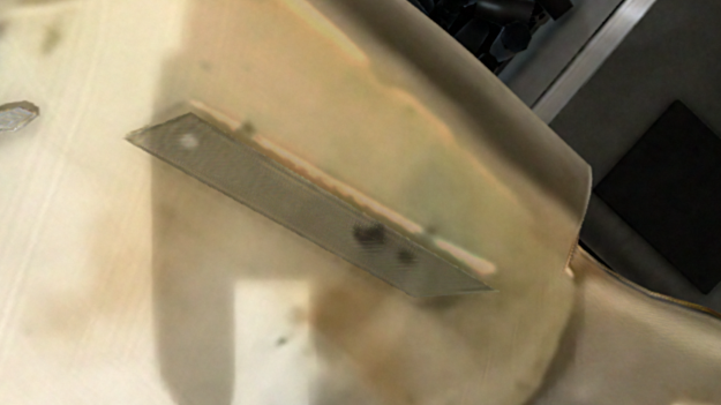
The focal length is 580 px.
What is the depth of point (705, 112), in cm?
71.5
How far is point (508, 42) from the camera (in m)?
0.497
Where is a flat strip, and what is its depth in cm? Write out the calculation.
Pixel: (240, 179)
Edge pixels: (155, 125), (466, 294)
Size in pixels = sqrt((466 - 155)^2 + (294 - 125)^2) = 354 px
True size: about 9.6 cm
Depth = focal length * true size / size in pixels = 580 * 9.6 / 354 = 15.7 cm
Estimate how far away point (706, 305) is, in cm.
74.1
